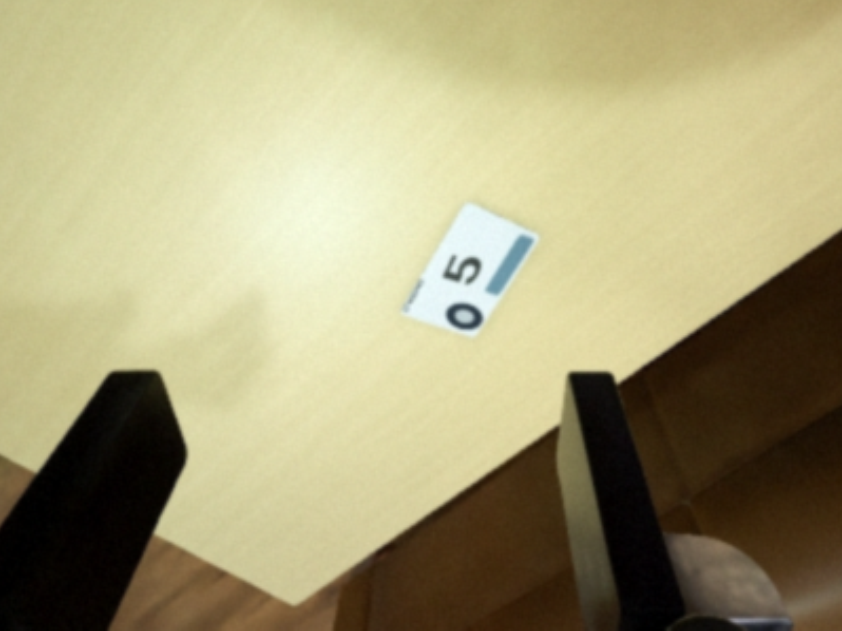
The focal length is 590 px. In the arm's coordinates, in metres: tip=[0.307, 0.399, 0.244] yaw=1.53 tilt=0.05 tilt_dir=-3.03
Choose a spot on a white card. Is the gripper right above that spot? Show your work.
White card: at (475, 285)
Spot straight below the gripper: (428, 85)
Offset right in the image ≈ 0.026 m
Offset up in the image ≈ -0.119 m
Image right, in the arm's axes = (cos(yaw), sin(yaw)) = (cos(1.53), sin(1.53)) = (0.041, 0.999)
Image up, in the arm's axes = (-sin(yaw), cos(yaw)) = (-0.999, 0.041)
Move = offset right * image right + offset up * image up = 0.026 * (0.041, 0.999) + (-0.119) * (-0.999, 0.041) = (0.120, 0.021) m
Target = tip + move = (0.307, 0.399) + (0.120, 0.021) = (0.427, 0.420) m
Length of the move = sqrt(0.120^2 + 0.021^2) = 0.122 m
Lined up (within 0.02 m)? 0.122 >= 0.02, so no
